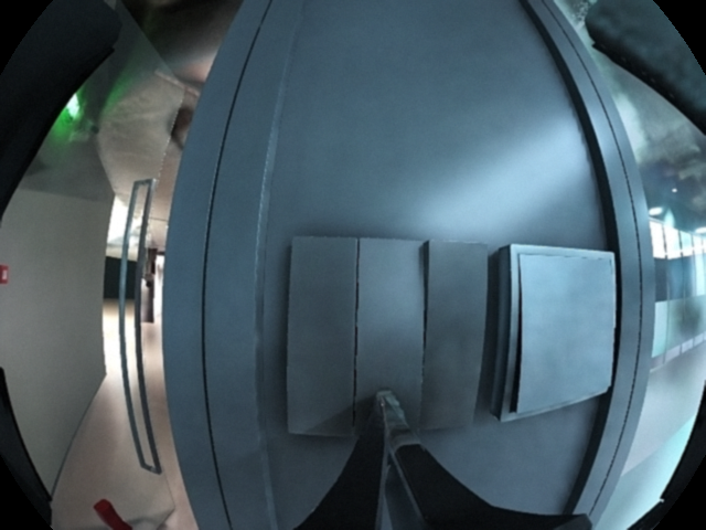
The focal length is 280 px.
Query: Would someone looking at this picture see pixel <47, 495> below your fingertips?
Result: Yep.
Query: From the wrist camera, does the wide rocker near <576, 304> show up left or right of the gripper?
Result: Right.
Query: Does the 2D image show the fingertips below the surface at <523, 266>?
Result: Yep.
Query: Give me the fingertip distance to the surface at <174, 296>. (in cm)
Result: Approx. 10.4 centimetres.
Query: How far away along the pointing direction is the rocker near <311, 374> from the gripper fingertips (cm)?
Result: Approx. 1.0 centimetres.
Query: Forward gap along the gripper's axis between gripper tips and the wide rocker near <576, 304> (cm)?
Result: Approx. 2.0 centimetres.
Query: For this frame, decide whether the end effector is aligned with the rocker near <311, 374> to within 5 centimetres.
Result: Yep.
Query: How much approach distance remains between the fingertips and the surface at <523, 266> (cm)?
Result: Approx. 2.8 centimetres.
